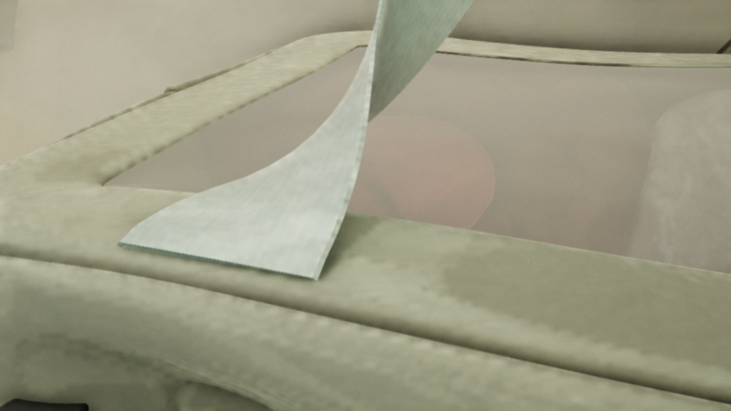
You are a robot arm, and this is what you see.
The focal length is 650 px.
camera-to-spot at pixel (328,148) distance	7.3 cm
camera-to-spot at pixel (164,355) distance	6.3 cm
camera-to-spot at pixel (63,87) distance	25.6 cm
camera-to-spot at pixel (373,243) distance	6.7 cm
